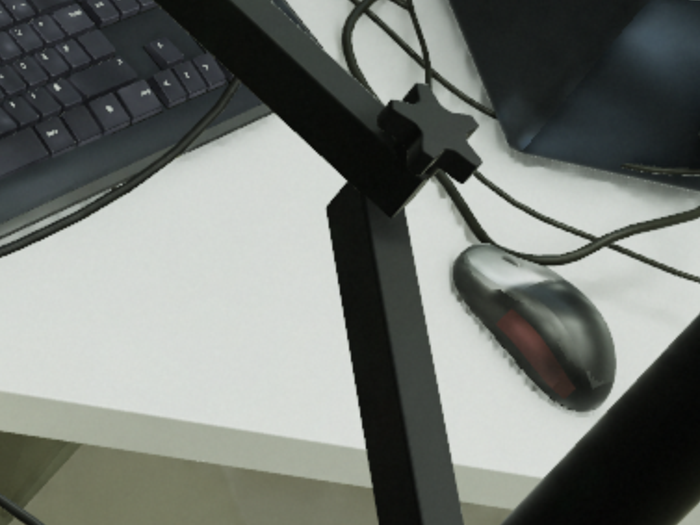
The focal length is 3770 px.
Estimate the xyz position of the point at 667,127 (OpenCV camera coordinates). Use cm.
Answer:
(18.8, -8.0, 224.0)

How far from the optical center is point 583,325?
6.825ft

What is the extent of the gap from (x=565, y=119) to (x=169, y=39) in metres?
0.262

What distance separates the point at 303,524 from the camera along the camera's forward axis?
7.591ft

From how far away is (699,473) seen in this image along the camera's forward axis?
0.938 metres

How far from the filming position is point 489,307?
2.088 meters

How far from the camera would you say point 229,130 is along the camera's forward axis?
2069 millimetres

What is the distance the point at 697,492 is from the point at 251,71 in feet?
1.854

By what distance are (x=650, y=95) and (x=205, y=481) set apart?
0.369 metres

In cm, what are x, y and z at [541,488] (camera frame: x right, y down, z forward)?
(4.9, 5.8, 96.7)

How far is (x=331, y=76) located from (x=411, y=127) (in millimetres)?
41

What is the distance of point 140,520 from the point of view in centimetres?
235.7

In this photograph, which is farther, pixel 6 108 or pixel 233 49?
pixel 6 108

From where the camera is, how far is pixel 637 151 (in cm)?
224.9

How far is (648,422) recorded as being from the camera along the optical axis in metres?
0.935
